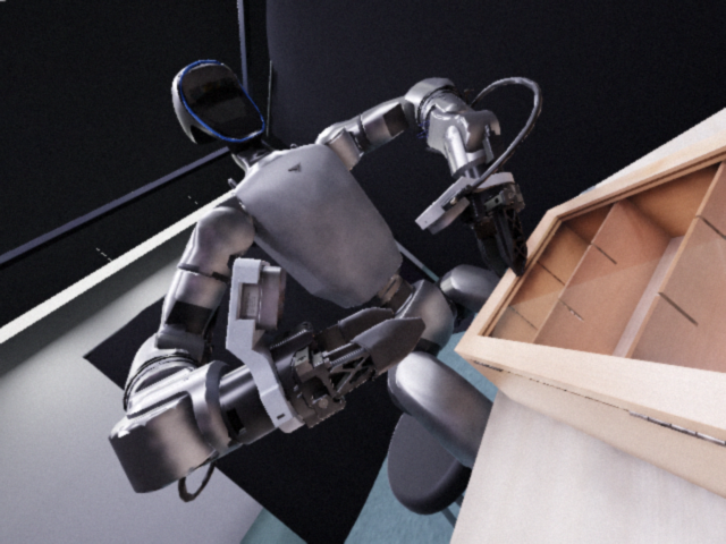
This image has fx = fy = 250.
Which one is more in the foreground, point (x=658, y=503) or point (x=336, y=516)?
point (x=658, y=503)

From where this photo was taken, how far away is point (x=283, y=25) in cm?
around 138.7 centimeters

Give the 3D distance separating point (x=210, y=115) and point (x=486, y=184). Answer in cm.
around 42.2 centimeters

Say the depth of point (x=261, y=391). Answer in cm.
around 15.2 centimeters

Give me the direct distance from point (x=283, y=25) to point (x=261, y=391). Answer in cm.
around 193.1 centimeters

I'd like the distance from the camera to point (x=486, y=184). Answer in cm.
around 27.5 centimeters

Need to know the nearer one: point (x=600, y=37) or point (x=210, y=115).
point (x=210, y=115)

